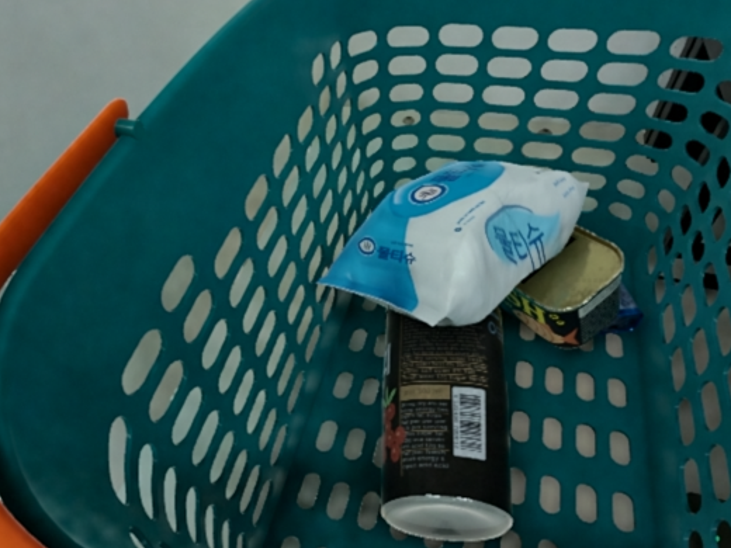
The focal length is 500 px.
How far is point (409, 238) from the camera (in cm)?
24.5
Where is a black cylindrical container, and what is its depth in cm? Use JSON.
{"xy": [456, 481], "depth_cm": 21.8}
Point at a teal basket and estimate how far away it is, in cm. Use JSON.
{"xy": [72, 301], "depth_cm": 13.5}
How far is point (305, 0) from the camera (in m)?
0.250
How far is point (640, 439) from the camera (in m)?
0.288
